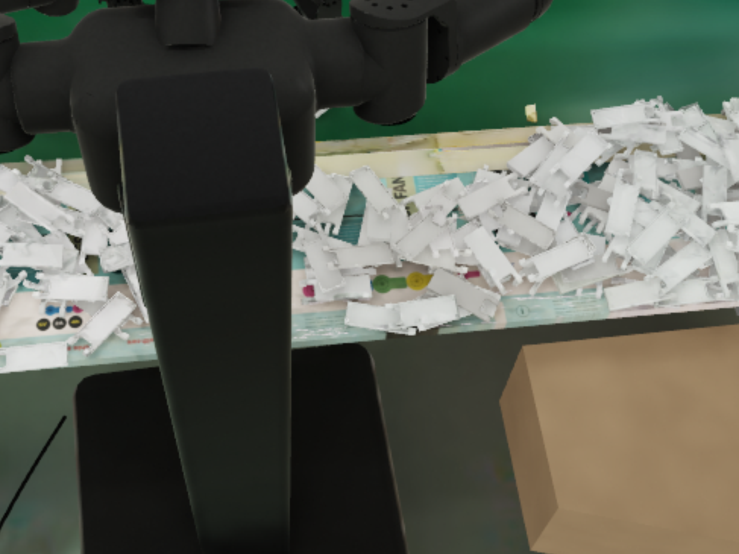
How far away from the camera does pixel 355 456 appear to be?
7.198ft

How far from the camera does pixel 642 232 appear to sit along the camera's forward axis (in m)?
1.817

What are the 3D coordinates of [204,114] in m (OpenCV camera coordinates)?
(-0.153, -0.150, 1.102)

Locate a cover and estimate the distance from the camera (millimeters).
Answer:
[327,278], 1797 millimeters

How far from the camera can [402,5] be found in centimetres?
130.2

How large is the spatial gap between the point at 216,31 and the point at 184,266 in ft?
0.961

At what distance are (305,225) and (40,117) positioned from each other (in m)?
0.626

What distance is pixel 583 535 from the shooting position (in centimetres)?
182.8

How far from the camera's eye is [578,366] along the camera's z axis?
1.856m

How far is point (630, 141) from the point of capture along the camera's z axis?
1.931 metres

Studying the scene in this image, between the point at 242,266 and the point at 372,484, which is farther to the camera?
the point at 372,484

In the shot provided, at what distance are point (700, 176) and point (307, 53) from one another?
85.8 cm

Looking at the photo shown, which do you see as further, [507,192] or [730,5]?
[730,5]

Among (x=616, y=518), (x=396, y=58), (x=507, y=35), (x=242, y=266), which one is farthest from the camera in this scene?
(x=616, y=518)

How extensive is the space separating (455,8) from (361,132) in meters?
0.651

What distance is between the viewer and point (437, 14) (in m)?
1.315

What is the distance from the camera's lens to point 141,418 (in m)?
2.204

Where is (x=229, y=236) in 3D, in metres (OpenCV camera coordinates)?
(-0.127, -0.037, 1.087)
